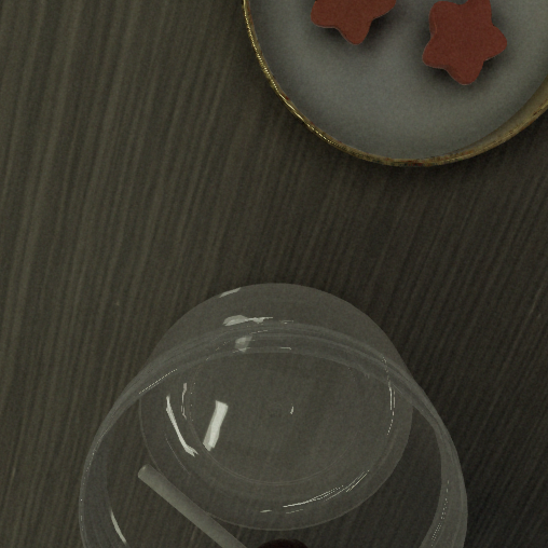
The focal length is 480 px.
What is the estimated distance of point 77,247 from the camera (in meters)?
0.139

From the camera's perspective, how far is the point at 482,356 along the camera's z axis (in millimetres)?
145

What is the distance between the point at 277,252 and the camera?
0.139 meters

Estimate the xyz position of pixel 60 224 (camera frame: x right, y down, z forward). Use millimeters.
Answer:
(-61, -14, 138)

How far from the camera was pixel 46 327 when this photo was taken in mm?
145

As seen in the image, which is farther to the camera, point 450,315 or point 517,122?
point 450,315

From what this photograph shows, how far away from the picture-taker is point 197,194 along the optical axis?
13.5cm

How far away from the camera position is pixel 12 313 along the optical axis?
144 millimetres

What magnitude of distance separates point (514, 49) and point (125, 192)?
0.109m

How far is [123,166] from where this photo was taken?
133 millimetres

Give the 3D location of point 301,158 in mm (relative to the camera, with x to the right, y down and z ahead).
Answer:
(8, -32, 132)

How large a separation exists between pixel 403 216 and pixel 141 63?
0.269 ft

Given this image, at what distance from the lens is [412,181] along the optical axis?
0.133 meters

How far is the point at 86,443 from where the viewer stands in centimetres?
15.4

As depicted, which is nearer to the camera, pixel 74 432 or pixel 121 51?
pixel 121 51

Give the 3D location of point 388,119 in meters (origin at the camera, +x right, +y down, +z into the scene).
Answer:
(0.030, -0.041, 0.127)

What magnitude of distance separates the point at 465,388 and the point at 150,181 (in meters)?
0.113

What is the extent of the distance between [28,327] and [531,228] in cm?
15.0

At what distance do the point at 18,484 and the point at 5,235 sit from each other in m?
0.083

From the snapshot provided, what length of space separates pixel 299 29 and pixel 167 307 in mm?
84

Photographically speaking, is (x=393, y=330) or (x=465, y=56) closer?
(x=465, y=56)
